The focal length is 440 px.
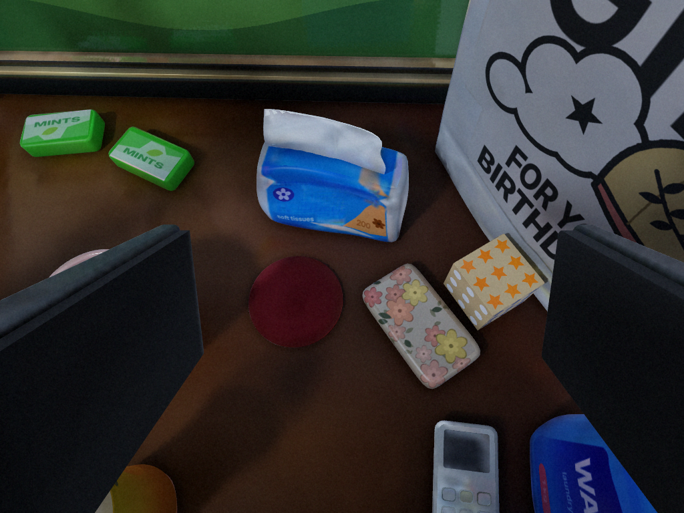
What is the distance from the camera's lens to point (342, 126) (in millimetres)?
368

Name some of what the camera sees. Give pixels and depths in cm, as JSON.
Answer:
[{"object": "red round coaster", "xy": [310, 305], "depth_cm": 42.5}, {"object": "small patterned cube", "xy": [492, 294], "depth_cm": 36.9}, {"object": "remote control", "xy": [465, 459], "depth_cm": 35.3}, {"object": "tissue pack", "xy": [326, 168], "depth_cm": 38.6}, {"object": "patterned flat case", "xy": [418, 330], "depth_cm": 39.5}]

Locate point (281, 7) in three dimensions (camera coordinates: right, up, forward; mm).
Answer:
(-61, 250, 443)

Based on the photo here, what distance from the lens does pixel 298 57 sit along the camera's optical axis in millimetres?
487

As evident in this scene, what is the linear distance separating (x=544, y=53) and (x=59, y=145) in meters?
0.494

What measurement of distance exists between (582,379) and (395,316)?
0.326 metres

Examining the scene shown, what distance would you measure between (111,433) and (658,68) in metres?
0.281

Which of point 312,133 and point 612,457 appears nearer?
point 612,457

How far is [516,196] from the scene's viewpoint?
37.2cm

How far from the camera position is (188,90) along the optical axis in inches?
20.45

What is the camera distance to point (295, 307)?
42.5cm

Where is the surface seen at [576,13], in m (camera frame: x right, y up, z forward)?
(0.133, 0.138, 0.252)

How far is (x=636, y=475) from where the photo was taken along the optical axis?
6.1 centimetres

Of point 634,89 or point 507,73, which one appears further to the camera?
point 507,73

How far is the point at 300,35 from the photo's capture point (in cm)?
46.8

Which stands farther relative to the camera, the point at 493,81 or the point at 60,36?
the point at 60,36

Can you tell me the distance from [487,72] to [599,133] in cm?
10.1

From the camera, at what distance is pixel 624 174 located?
27.4 cm
